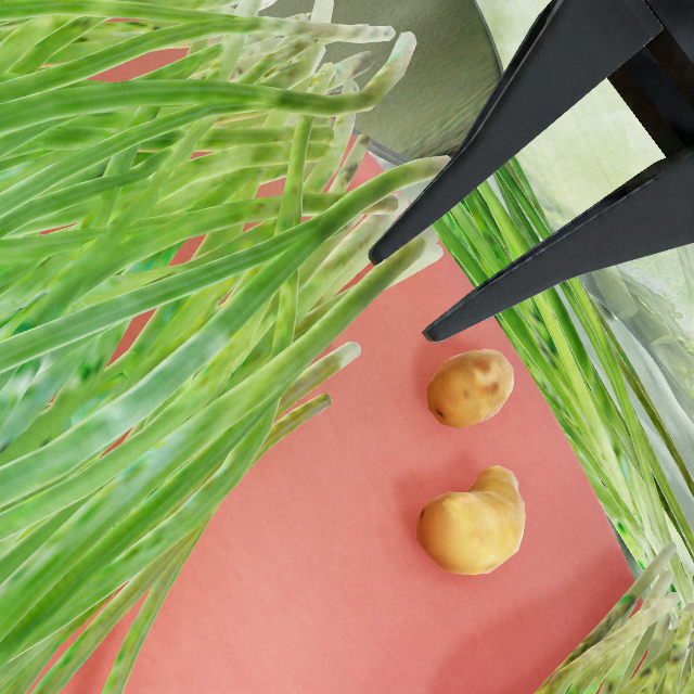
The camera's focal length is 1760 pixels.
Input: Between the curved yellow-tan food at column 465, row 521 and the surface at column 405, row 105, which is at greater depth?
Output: surface at column 405, row 105
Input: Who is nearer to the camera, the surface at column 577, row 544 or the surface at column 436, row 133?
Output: surface at column 577, row 544
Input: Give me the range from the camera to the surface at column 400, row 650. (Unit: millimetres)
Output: 417
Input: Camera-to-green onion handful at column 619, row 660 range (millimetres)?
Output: 450
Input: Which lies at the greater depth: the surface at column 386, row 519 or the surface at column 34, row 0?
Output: surface at column 386, row 519
